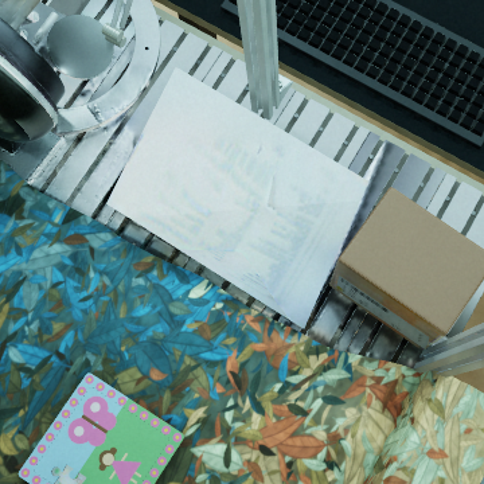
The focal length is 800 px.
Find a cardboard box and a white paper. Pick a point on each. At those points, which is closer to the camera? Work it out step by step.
Cardboard box: pixel (393, 248), depth: about 91.2 cm
White paper: pixel (281, 225), depth: about 102.3 cm
Depths: 91.2 < 102.3
Answer: cardboard box
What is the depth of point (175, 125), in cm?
104.7
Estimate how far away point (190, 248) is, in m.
1.017
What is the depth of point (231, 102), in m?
1.057
